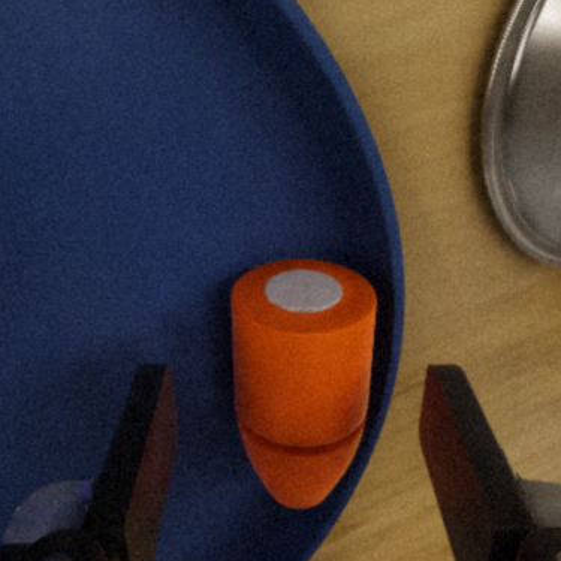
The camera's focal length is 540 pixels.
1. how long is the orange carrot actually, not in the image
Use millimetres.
61 mm
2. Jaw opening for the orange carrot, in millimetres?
30 mm
